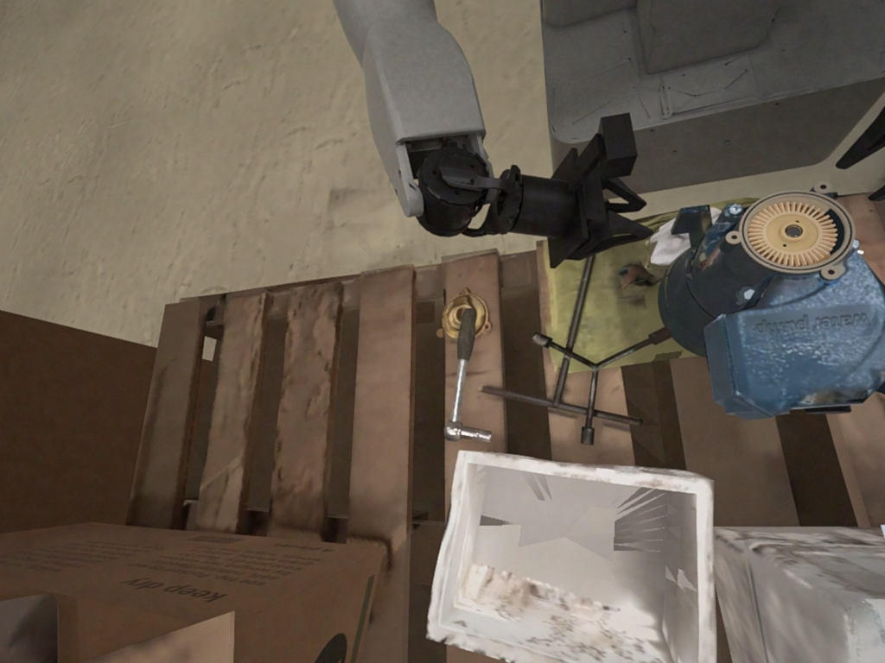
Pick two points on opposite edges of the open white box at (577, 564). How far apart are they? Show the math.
Physical span ≈ 24.4 cm
Edge pixels: (440, 552), (714, 576)
Span in pixels = √((714 − 440)² + (576 − 552)²) = 275 px
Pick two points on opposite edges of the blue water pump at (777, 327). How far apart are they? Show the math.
Physical span ≈ 17.5 cm
Edge pixels: (753, 203), (793, 409)
Span in pixels = √((793 − 753)² + (409 − 203)²) = 210 px
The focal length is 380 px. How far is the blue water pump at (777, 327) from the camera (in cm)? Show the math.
Depth = focal length × physical span ÷ span in pixels = 380 × 17.5 ÷ 210 = 31.7 cm
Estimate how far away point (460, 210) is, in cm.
34.3
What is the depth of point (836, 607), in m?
0.208
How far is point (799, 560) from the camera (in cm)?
26.7
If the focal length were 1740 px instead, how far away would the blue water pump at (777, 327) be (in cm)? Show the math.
Depth = focal length × physical span ÷ span in pixels = 1740 × 17.5 ÷ 210 = 145.0 cm
